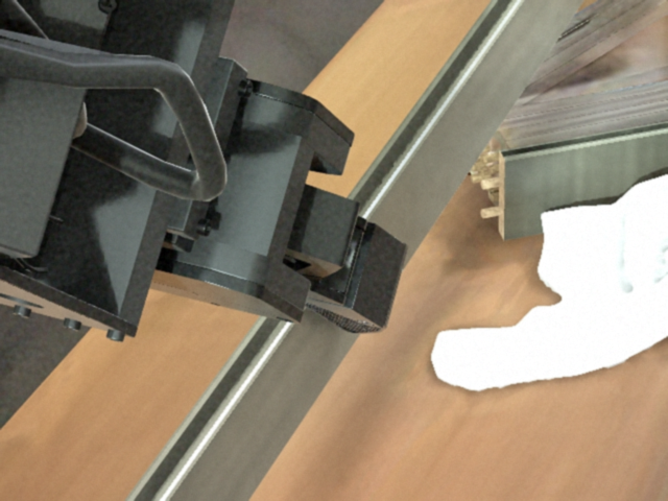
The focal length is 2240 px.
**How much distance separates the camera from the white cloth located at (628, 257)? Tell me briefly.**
It's roughly 1341 millimetres from the lens.

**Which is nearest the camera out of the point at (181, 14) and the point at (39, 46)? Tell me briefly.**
That would be the point at (39, 46).

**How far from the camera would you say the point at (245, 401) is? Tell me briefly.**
663 millimetres from the camera.

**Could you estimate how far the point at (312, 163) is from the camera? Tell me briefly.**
596 millimetres or so.

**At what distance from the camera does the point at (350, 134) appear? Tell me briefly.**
Its depth is about 598 millimetres.

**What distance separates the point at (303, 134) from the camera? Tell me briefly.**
It's roughly 570 millimetres from the lens.

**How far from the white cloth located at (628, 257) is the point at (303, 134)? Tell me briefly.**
The distance is about 793 millimetres.

